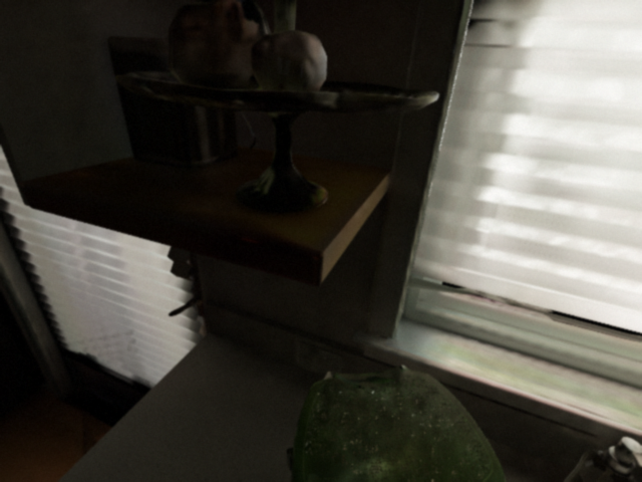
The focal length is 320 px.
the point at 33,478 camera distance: 135 centimetres
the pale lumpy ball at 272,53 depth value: 22 centimetres
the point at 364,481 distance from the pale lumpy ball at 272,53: 46 centimetres
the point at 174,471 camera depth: 59 centimetres
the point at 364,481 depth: 38 centimetres
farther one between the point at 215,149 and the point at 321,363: The point at 321,363
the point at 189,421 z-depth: 67 centimetres
